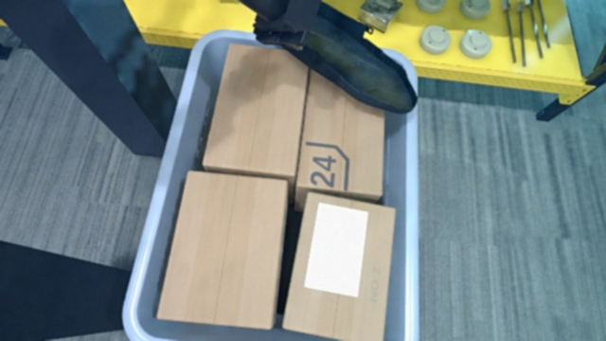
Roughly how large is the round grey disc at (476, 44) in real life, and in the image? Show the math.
Physical span ≈ 9.0 cm
Opposite edges: (462, 36), (488, 52)
Apparent span = √((488 - 462)² + (52 - 36)²) = 31 px
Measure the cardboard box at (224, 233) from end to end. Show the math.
Physical span ≈ 22.6 cm
Opposite edges: (215, 324), (231, 174)
Apparent span = √((231 - 215)² + (324 - 174)²) = 151 px
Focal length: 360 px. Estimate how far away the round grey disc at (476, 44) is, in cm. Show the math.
Distance = focal length × physical span / apparent span = 360 × 9.0 / 31 = 104.5 cm
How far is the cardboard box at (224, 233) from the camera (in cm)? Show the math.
Distance = focal length × physical span / apparent span = 360 × 22.6 / 151 = 53.9 cm
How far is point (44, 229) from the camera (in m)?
1.07
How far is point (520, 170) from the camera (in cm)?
120.6
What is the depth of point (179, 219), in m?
0.56
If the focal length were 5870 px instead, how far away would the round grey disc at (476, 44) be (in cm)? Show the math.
Distance = focal length × physical span / apparent span = 5870 × 9.0 / 31 = 1704.2 cm
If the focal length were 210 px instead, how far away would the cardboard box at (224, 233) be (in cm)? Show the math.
Distance = focal length × physical span / apparent span = 210 × 22.6 / 151 = 31.4 cm
